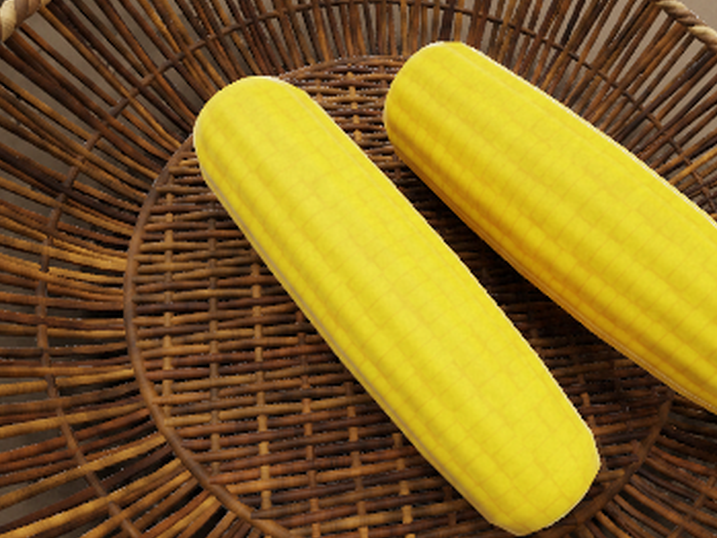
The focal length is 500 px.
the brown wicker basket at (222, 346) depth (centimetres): 17
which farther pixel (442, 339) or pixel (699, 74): pixel (699, 74)
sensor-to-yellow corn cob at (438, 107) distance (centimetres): 16
